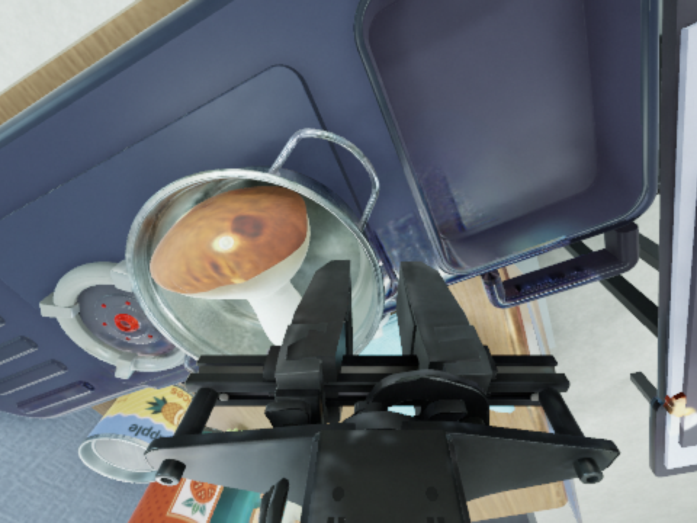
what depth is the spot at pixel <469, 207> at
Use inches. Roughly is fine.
Its depth is about 7 inches.
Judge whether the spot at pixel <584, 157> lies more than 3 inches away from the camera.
yes
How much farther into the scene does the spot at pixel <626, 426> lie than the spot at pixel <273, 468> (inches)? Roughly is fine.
The spot at pixel <626, 426> is 50 inches farther back.
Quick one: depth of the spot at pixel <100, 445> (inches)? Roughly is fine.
The spot at pixel <100, 445> sits about 11 inches away.
